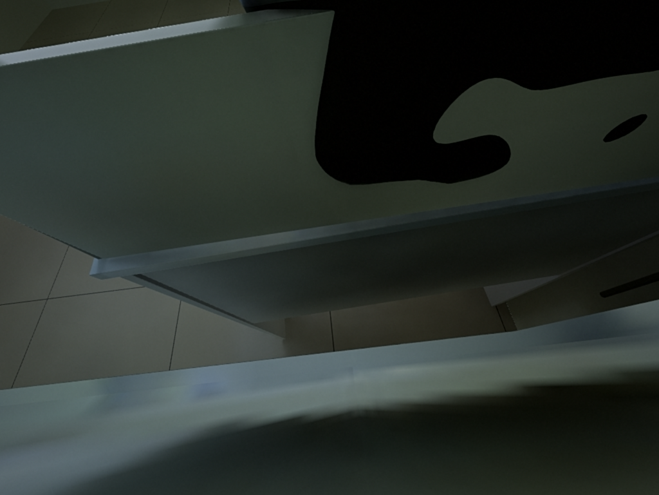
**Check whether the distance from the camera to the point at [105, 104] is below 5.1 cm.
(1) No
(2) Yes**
1

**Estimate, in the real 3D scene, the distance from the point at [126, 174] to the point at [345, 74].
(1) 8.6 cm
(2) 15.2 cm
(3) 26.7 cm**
2

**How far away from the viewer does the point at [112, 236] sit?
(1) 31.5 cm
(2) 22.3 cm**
2

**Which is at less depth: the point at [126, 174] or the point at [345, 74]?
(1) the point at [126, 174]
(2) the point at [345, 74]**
2

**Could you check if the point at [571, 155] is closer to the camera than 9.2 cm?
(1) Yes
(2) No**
2

